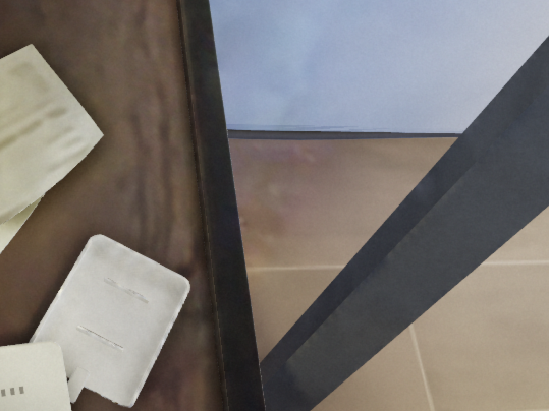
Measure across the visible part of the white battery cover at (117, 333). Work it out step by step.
Real size ≈ 5.0 cm
Endpoints: (53, 300), (157, 354)
Apparent size = sqrt((157 - 53)^2 + (354 - 300)^2) = 117 px
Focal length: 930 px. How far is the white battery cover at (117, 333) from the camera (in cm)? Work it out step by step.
Distance = focal length * real size / apparent size = 930 * 5.0 / 117 = 39.7 cm
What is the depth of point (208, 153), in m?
0.456
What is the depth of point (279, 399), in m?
0.977
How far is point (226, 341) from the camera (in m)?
0.406
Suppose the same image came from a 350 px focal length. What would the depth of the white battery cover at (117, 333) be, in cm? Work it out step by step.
Distance = focal length * real size / apparent size = 350 * 5.0 / 117 = 15.0 cm
